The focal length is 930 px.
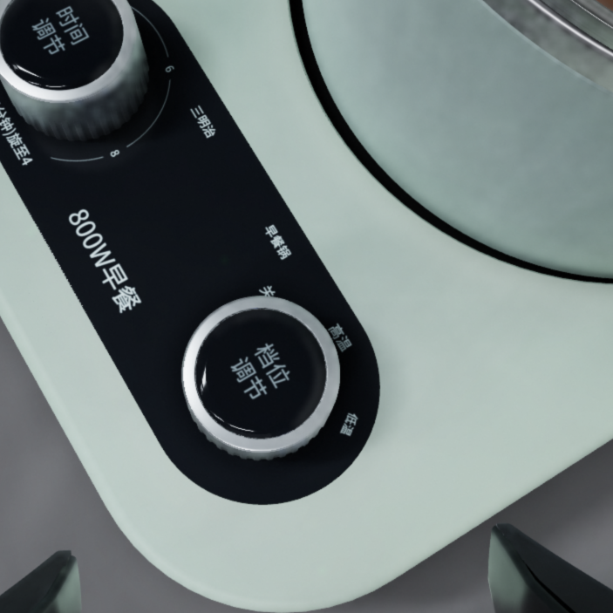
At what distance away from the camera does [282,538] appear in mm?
198

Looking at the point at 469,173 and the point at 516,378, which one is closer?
the point at 469,173

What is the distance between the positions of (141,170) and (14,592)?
12.4 centimetres

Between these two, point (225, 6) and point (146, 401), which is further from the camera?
point (225, 6)

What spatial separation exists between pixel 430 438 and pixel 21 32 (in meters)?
0.12

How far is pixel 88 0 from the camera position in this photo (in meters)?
0.20

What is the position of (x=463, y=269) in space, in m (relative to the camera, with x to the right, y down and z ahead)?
(0.036, -0.008, 0.213)

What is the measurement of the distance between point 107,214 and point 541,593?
5.47 inches

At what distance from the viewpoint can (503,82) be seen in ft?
0.49

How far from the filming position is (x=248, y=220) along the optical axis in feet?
0.70

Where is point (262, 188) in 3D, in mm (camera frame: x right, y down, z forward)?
(-10, -27, 215)

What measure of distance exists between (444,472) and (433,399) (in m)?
0.02

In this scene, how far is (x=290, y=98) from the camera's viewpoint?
0.22m

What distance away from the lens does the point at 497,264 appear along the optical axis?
214 mm

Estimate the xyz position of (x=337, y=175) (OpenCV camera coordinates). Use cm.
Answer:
(0.7, -3.1, 21.7)

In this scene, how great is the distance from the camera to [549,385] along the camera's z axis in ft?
0.69

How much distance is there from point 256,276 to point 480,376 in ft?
0.18

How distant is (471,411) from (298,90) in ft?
0.28

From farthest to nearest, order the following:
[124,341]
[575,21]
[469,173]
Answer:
[124,341], [469,173], [575,21]

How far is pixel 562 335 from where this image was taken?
211 millimetres

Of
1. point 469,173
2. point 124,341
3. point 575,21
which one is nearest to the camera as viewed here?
point 575,21

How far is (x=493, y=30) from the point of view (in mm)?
139

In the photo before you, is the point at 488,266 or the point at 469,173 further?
the point at 488,266
